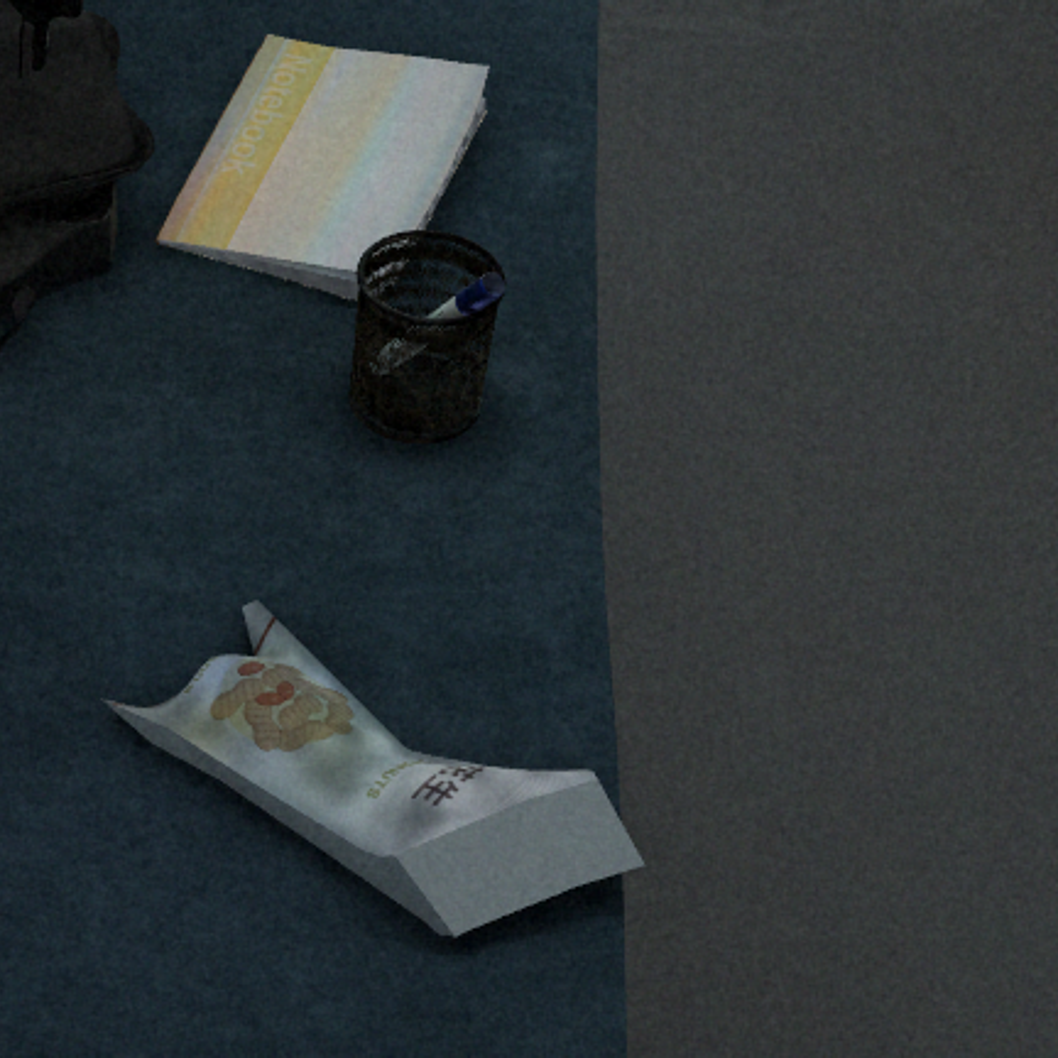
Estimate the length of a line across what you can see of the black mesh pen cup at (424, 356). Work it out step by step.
Actual span ≈ 12.8 cm
Opposite edges: (419, 443), (433, 230)
Span in pixels = sqrt((433 - 419)^2 + (443 - 230)^2) = 213 px
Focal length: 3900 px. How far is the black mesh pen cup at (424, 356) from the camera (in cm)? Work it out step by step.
Distance from the camera = focal length * actual span / span in pixels = 3900 * 12.8 / 213 = 234.4 cm
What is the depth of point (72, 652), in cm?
217.7
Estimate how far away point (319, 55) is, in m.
2.57
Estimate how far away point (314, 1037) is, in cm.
199.0
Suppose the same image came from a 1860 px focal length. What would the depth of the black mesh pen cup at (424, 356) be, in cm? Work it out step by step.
Distance from the camera = focal length * actual span / span in pixels = 1860 * 12.8 / 213 = 111.8 cm
